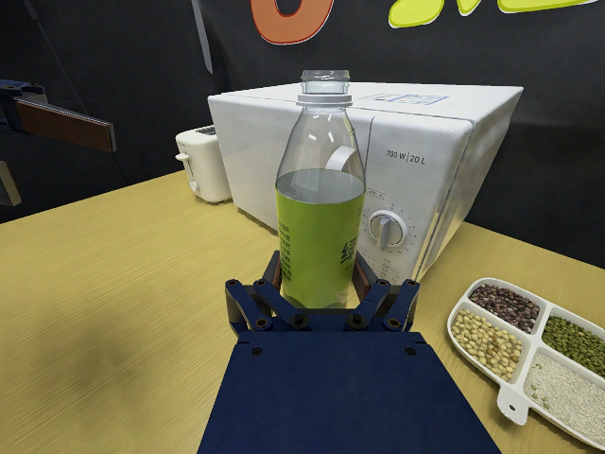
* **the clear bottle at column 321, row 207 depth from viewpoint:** 5.2 in
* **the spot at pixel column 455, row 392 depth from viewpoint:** 2.9 in
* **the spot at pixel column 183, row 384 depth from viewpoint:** 10.3 in
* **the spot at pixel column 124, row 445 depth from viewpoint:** 8.7 in
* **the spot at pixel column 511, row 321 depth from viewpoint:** 11.7 in
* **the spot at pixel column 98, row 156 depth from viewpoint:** 37.1 in
